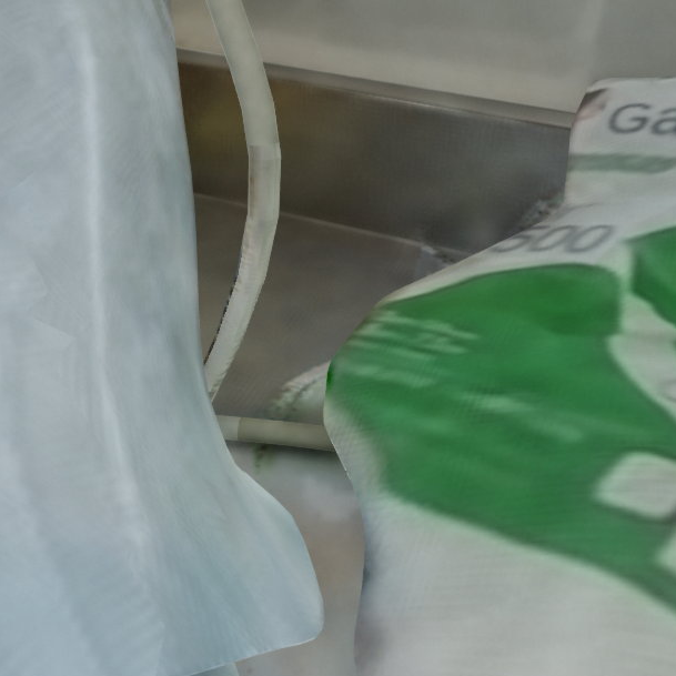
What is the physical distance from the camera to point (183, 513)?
9.9cm

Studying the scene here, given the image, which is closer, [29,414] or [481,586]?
[29,414]

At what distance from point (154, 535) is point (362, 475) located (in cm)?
7.0

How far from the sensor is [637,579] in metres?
0.112

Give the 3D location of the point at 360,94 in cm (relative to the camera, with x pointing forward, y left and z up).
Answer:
(30.8, -0.8, 9.3)

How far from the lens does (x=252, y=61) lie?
0.562 feet

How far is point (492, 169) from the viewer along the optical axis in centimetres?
30.3

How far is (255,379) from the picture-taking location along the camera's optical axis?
0.265 m

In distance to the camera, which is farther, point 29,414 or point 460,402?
point 460,402

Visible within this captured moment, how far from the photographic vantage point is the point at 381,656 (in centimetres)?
12.9

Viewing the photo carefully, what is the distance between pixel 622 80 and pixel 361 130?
4.43 inches

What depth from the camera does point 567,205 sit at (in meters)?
0.206

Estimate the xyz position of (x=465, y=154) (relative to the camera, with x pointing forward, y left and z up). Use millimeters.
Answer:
(304, -48, 69)

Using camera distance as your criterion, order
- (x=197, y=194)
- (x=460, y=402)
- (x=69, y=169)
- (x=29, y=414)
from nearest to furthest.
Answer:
(x=29, y=414) → (x=69, y=169) → (x=460, y=402) → (x=197, y=194)

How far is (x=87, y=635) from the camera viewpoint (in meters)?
0.071

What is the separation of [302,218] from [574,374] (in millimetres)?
217

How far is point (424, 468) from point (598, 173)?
0.103 m
